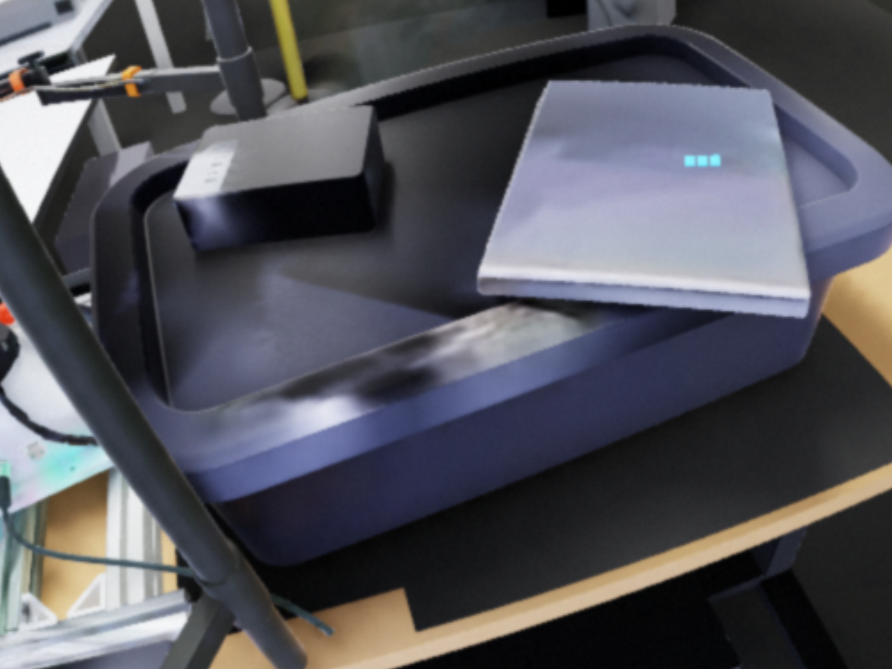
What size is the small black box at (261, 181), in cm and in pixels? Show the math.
Actual span: about 16.8 cm
Edge pixels: (175, 192), (382, 166)
Span in the image = sqrt((382 - 175)^2 + (192 - 166)^2) = 209 px
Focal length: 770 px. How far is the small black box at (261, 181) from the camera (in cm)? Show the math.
Depth = focal length * actual span / span in the image = 770 * 16.8 / 209 = 61.9 cm
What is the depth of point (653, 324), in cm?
49.0
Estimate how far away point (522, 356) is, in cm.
46.8
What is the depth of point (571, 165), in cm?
55.9
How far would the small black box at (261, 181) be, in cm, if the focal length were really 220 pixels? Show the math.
Depth = focal length * actual span / span in the image = 220 * 16.8 / 209 = 17.7 cm
